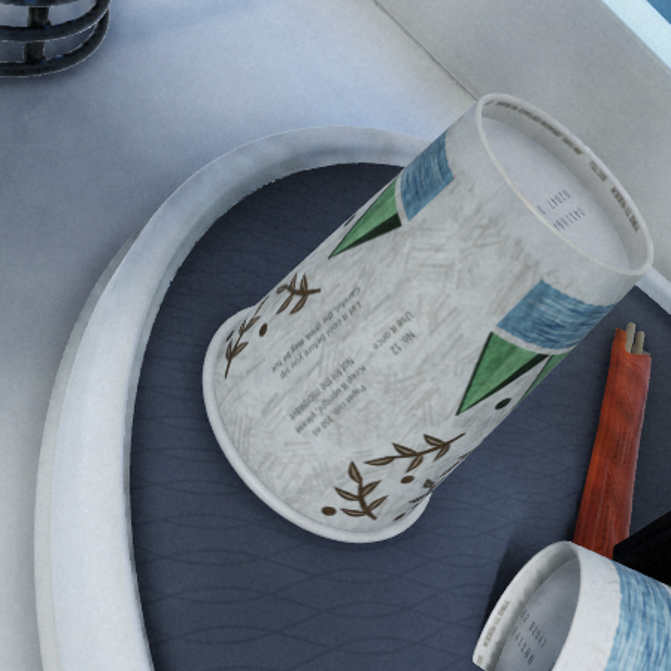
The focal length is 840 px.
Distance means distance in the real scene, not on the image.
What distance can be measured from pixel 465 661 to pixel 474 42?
433 millimetres

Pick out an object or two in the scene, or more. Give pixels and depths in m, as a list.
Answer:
- wire holder [36, 20]: 0.319 m
- red wrapped chopsticks [622, 448]: 0.361 m

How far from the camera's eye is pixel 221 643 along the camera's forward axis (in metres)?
0.208

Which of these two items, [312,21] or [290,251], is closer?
[290,251]

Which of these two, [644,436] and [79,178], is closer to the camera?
[79,178]

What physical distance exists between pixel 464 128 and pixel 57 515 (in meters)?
0.136

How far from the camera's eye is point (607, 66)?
0.531 metres

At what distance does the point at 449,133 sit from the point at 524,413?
6.69 inches

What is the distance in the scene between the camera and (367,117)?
47.2 cm

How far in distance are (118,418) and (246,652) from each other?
0.067m

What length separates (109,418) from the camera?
0.706ft

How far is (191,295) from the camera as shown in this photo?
0.910ft

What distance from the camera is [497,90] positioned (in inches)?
22.42

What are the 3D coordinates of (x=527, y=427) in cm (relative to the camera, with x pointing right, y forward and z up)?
(7.8, 34.1, -3.8)

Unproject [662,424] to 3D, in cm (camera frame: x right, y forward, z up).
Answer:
(16.2, 41.0, -4.4)

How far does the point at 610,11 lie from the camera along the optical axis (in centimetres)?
51.7

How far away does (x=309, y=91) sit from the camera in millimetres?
450
